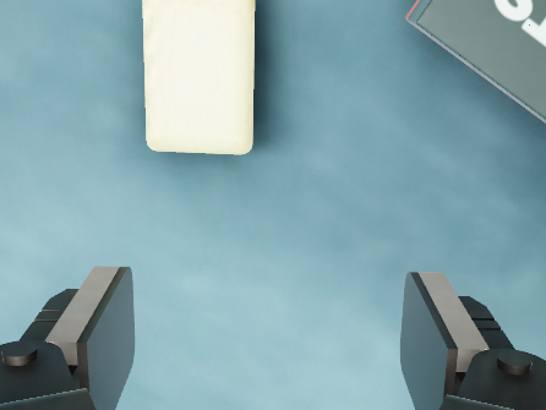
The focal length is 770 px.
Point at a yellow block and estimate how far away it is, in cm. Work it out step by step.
Position in the image: (205, 56)
Edges: (144, 67), (253, 67)
Span in pixels = 253 - 144 = 109 px
Physical span ≈ 2.6 cm
Depth = focal length · physical span / span in pixels = 770 · 2.6 / 109 = 18.4 cm
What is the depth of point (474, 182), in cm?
20.7
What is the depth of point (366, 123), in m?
0.20
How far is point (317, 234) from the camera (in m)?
0.21
